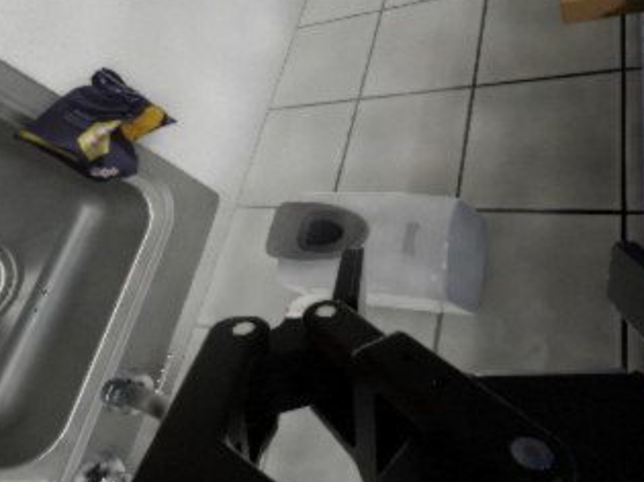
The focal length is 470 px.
**Question:** From where this photo was taken, how far away is point (74, 197)? Report lengths in cm. No need to be exact. Say it as you would aloud.
**Answer:** Seventy-five centimetres.

**Question:** What distance is there between the wall-mounted dispenser near (322, 233) and point (481, 235)? Report lengths in cm. No need to be exact. Say it as you would aloud.
**Answer:** Twenty centimetres.

**Question:** Less than 90 centimetres between the lens and the wall-mounted dispenser near (322, 233)? Yes or no?
**Answer:** Yes.

**Question:** Distance of point (569, 188) from the lens? Report lengths in cm. No need to be exact. Say it as you would aloud.
**Answer:** Fifty-four centimetres.

**Question:** Need the farther of point (48, 197) and point (481, 235) from the camera.
**Answer:** Point (48, 197).

**Question:** What's the camera's distance to point (172, 460)? Report lengths in cm. No need to be exact. Say it as you would aloud.
**Answer:** Eight centimetres.

